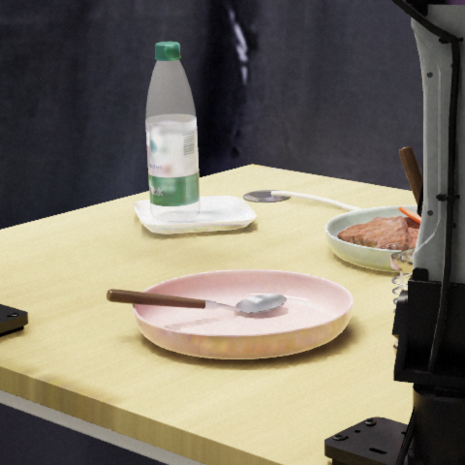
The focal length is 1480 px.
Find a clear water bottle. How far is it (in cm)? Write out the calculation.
Pixel: (169, 127)
Endpoints: (167, 61), (176, 221)
Span in the image = √((176 - 167)² + (221 - 61)²) = 160 px
True span ≈ 19.8 cm
Depth = focal length × true span / span in the image = 1480 × 19.8 / 160 = 183.2 cm
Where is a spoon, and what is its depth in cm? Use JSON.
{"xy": [127, 295], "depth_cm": 140.2}
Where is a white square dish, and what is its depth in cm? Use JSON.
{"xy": [215, 206], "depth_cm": 189.6}
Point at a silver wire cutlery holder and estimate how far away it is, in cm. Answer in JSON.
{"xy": [400, 259], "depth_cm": 132.0}
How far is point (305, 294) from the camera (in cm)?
149.4
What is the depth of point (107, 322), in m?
1.46
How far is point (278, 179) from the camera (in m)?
2.06
